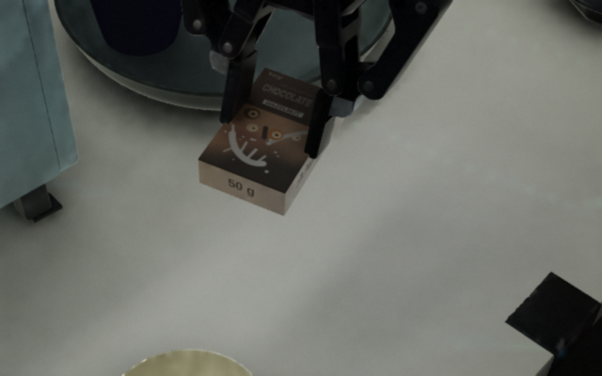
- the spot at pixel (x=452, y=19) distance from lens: 77 cm
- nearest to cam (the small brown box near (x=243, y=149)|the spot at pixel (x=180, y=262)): the small brown box near (x=243, y=149)
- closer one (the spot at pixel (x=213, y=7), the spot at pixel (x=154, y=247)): the spot at pixel (x=213, y=7)
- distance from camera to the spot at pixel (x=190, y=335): 57 cm
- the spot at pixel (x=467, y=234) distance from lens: 63 cm
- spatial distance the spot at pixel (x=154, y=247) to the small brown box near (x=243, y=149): 13 cm
